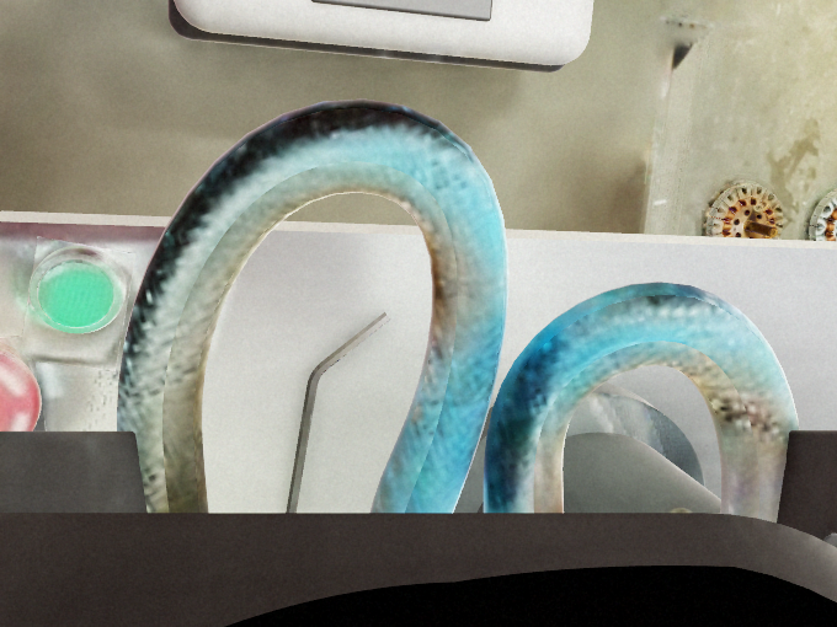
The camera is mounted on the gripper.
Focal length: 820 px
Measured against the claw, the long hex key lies left.
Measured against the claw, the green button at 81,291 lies left.
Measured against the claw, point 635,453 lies right.
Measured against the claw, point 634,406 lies right.
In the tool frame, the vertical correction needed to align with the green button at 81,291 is 13 millimeters down.
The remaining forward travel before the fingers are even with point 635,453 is 203 millimeters.
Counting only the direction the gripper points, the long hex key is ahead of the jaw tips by 215 millimeters.
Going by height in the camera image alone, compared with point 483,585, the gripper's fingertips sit higher.
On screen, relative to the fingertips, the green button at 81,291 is higher.
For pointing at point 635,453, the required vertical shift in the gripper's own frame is down.
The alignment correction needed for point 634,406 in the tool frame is 67 millimeters right and 72 millimeters down.
